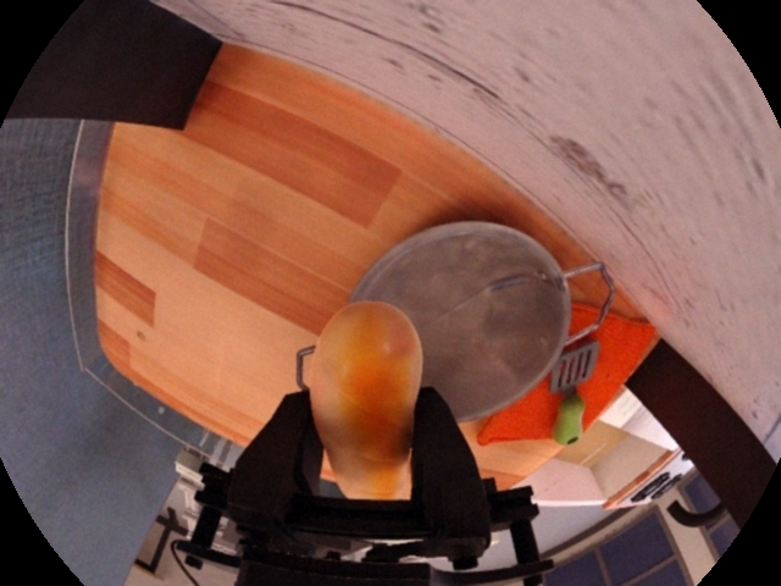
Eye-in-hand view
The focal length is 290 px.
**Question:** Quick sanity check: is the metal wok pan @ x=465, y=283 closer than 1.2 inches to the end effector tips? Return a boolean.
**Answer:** False

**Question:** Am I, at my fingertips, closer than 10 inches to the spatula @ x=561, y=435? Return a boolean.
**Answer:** True

